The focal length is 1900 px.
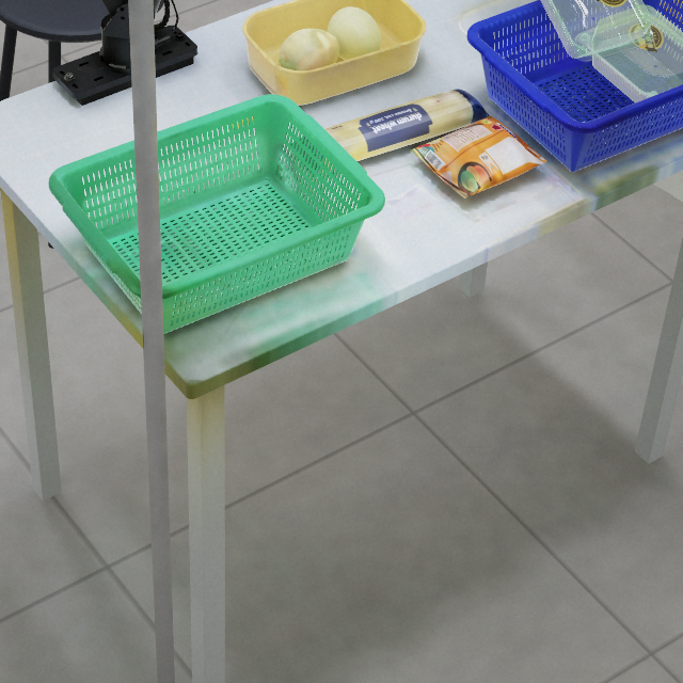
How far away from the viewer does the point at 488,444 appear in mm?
3181

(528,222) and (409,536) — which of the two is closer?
(528,222)

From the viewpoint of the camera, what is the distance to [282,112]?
2443mm

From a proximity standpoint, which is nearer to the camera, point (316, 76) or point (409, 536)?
point (316, 76)

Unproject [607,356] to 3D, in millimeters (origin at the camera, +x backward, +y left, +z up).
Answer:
(-3342, -468, -27)

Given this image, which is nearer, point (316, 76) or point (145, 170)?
point (145, 170)

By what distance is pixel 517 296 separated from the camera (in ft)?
11.30

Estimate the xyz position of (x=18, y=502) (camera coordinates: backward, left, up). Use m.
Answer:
(-3.048, 0.518, -0.258)

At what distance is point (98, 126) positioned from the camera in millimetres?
2560

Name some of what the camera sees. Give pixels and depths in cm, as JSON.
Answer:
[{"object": "spaghetti pack", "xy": [413, 121], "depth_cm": 253.1}, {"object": "clear container", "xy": [587, 40], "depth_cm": 242.1}, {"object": "orange food packet", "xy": [462, 152], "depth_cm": 249.4}, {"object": "green basket", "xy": [342, 235], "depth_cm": 232.4}, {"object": "blue basket", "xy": [530, 54], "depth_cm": 264.5}]

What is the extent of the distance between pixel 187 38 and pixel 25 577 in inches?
34.63

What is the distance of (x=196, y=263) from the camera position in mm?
2360

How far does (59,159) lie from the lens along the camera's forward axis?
2.51m

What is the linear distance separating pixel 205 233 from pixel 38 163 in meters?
0.27

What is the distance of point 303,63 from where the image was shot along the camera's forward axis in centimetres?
259.9

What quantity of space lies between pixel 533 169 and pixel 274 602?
826mm

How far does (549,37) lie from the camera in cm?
265.0

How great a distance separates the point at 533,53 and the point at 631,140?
20.5 centimetres
